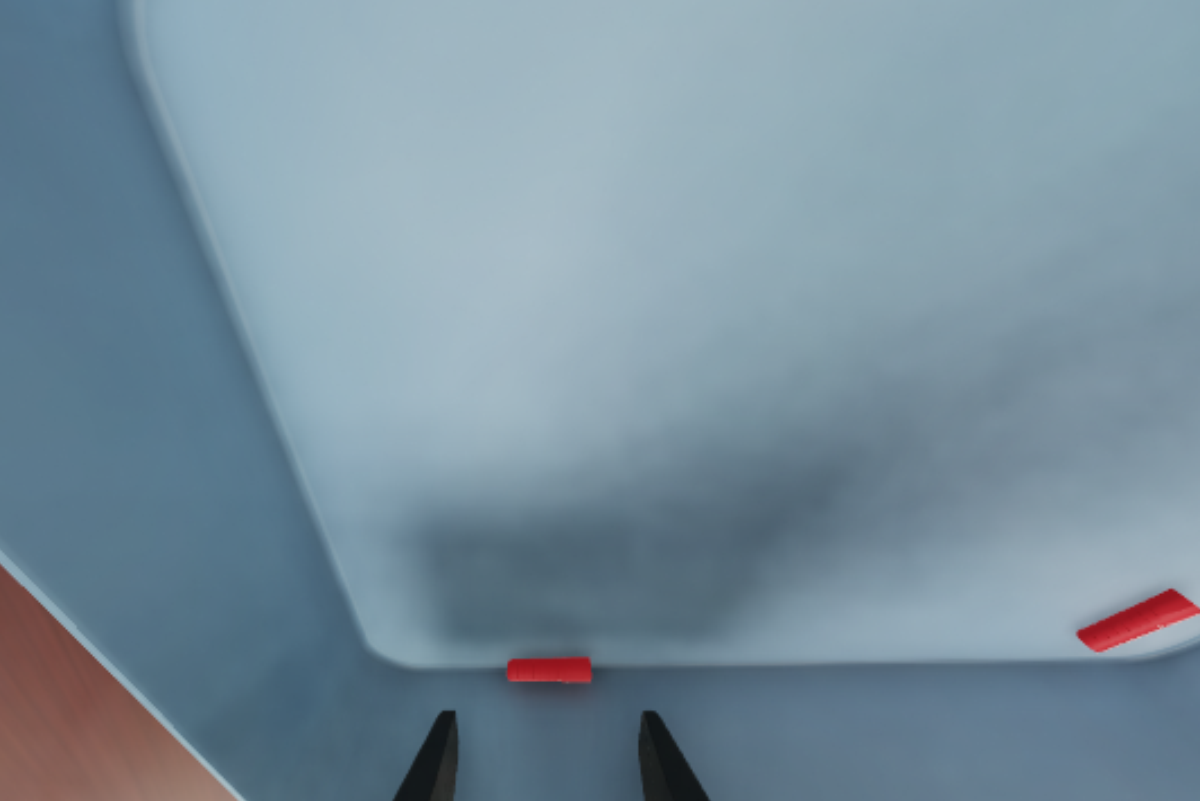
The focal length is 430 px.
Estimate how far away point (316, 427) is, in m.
0.09
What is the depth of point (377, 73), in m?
0.06
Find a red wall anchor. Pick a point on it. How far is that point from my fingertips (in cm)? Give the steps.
Where the fingertips would meet: pixel (548, 724), depth ≈ 9.9 cm
Red wall anchor: pixel (535, 669), depth ≈ 12.9 cm
Ahead = object depth − fingertip depth = 12.9 − 9.9 = 3.0 cm
Right of the fingertips ≈ -0.3 cm
Down from the fingertips ≈ 0.7 cm
Total distance = √(ahead² + right² + down²) = √(3.0² + (-0.3)² + 0.7²) = 3.1 cm
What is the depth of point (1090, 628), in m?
0.12
